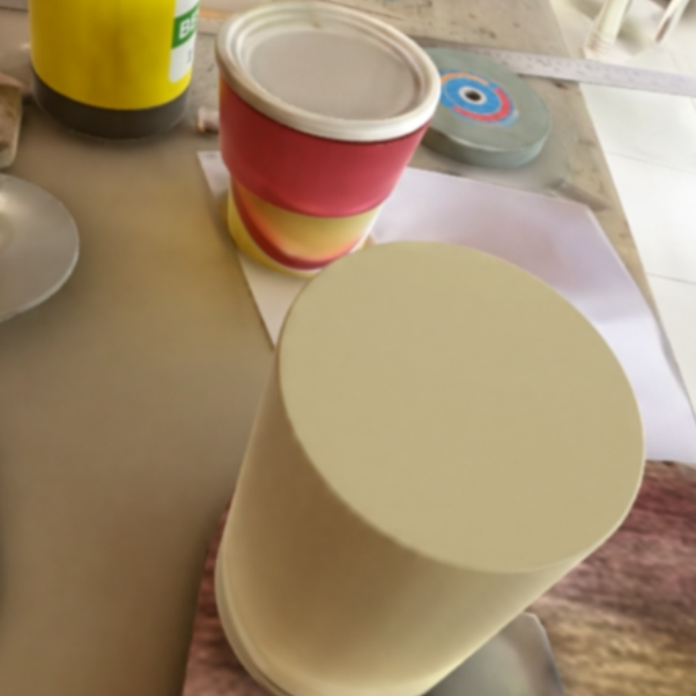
Is the point at 489,268 nearer the camera than the cream cylindrical container at 353,577, or is it the reverse?
Answer:
the cream cylindrical container at 353,577
Is the point at 692,595 nearer the camera than the point at 316,688, or is it the reverse?
Answer:
the point at 316,688
Is the point at 220,91 nearer the camera than the point at 611,81, or is it the reverse?
Answer:
the point at 220,91
Is the point at 661,34 nearer the camera than the red yellow tub at 296,176, or is it the reverse?
Answer:
the red yellow tub at 296,176
How far do you reckon the cream cylindrical container at 353,577 is from the red yellow tub at 296,176? In centimeters, please.
Answer:
about 22.2 centimetres
